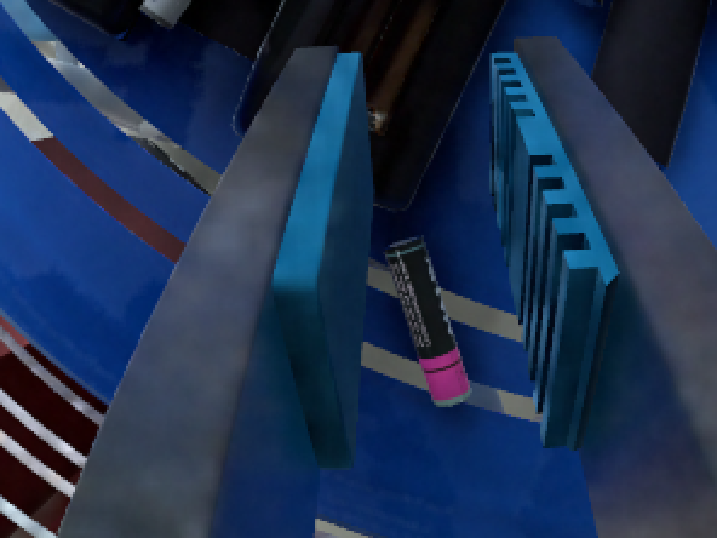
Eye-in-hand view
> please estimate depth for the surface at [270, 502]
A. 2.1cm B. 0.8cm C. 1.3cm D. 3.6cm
D
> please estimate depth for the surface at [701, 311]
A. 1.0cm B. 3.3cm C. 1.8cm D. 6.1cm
B
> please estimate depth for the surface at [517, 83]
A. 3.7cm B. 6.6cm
B
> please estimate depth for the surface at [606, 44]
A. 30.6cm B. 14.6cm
B
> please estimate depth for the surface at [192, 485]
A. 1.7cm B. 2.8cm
B
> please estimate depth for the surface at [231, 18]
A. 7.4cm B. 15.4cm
B
